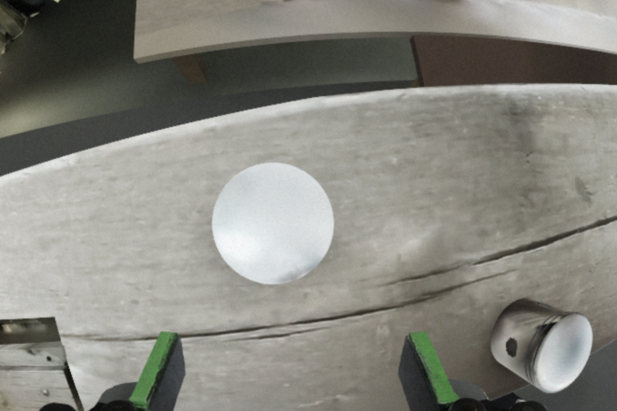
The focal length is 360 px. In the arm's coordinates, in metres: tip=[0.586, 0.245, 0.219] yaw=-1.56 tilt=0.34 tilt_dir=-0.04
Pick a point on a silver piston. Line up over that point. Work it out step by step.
Silver piston: at (261, 229)
Where the gripper would land: (288, 280)
Offset right in the picture ≈ -0.015 m
Offset up in the picture ≈ 0.043 m
Picture right, in the arm's axes = (cos(yaw), sin(yaw)) = (cos(-1.56), sin(-1.56)) = (0.011, -1.000)
Picture up, in the arm's axes = (-sin(yaw), cos(yaw)) = (1.000, 0.011)
Move = offset right × picture right + offset up × picture up = -0.015 × (0.011, -1.000) + 0.043 × (1.000, 0.011) = (0.043, 0.015) m
Goal = tip + move = (0.586, 0.245) + (0.043, 0.015) = (0.629, 0.260) m
Distance to move = √(0.043² + 0.015²) = 0.046 m
Lined up to begin with (within 0.02 m)? 0.046 ≥ 0.02, so no
